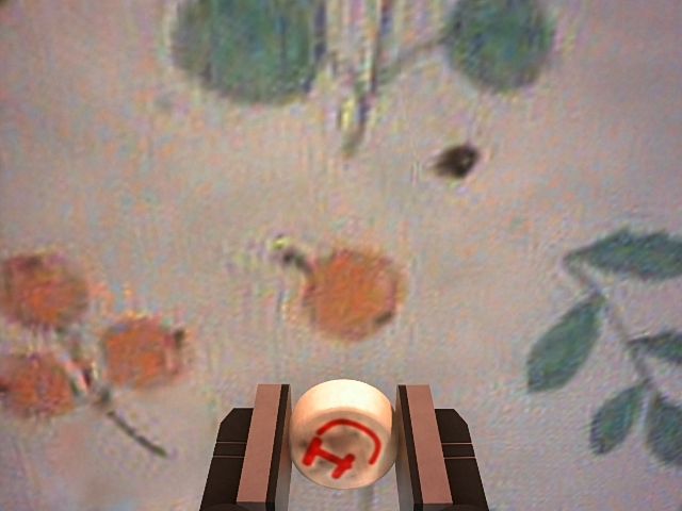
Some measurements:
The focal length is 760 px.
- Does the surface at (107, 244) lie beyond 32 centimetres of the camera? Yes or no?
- no
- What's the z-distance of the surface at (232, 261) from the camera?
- around 17.5 centimetres
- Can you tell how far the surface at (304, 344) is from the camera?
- around 18.5 centimetres
